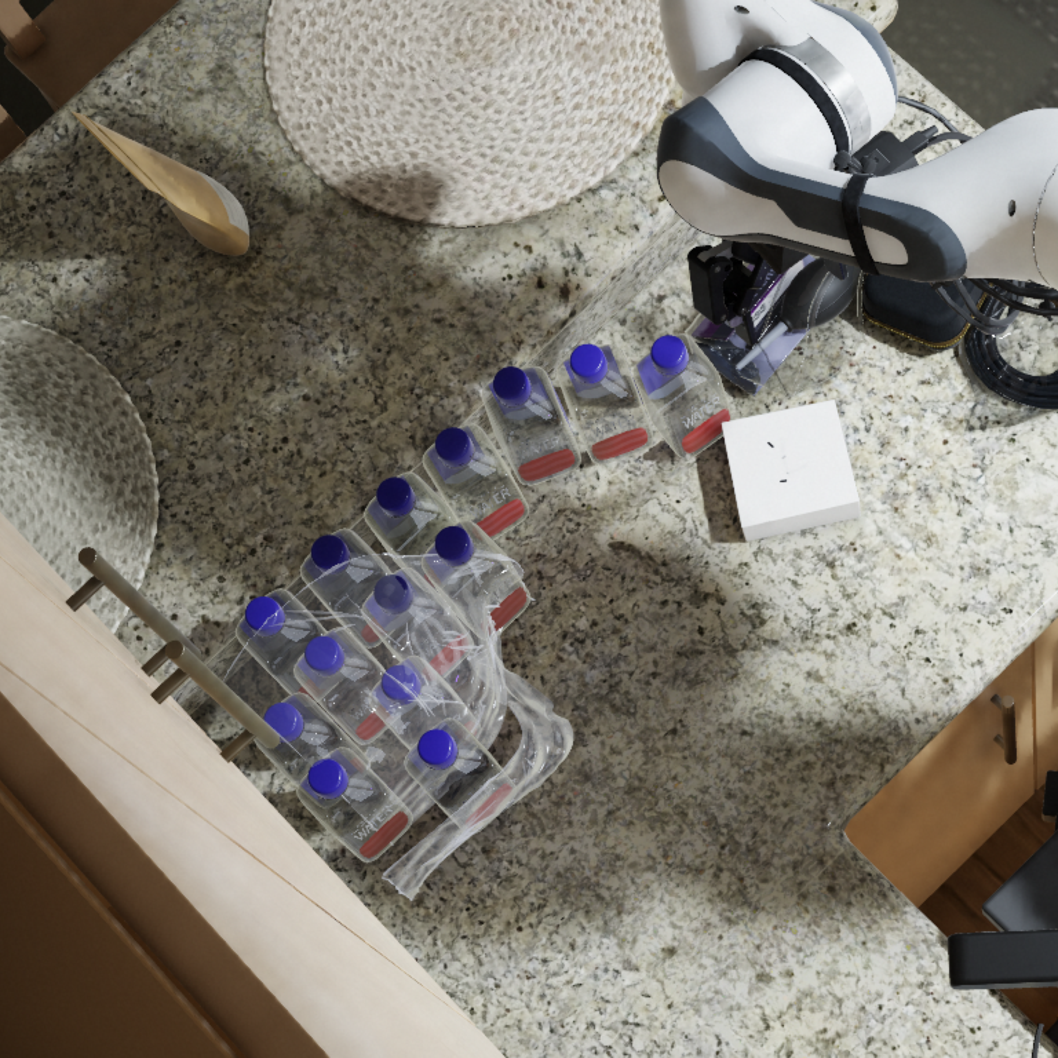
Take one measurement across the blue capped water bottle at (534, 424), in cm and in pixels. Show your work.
Real size: about 6.3 cm
Opposite edges: (497, 439), (564, 412)
Size in the image = sqrt((564 - 497)^2 + (439 - 412)^2) = 72 px
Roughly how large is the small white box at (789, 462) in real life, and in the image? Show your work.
Real size: about 10.6 cm
Opposite edges: (779, 410), (803, 528)
Size in the image = sqrt((803 - 779)^2 + (528 - 410)^2) = 120 px
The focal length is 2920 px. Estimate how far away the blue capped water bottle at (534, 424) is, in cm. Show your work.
Distance = focal length * real size / size in the image = 2920 * 6.3 / 72 = 255.5 cm
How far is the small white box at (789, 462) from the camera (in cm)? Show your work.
Distance = focal length * real size / size in the image = 2920 * 10.6 / 120 = 257.9 cm
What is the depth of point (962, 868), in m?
3.329
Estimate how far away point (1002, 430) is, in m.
2.586
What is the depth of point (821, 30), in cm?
197.2
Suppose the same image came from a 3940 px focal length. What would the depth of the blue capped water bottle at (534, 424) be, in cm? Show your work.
Distance = focal length * real size / size in the image = 3940 * 6.3 / 72 = 344.8 cm
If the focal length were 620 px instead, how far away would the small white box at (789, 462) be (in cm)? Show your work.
Distance = focal length * real size / size in the image = 620 * 10.6 / 120 = 54.8 cm
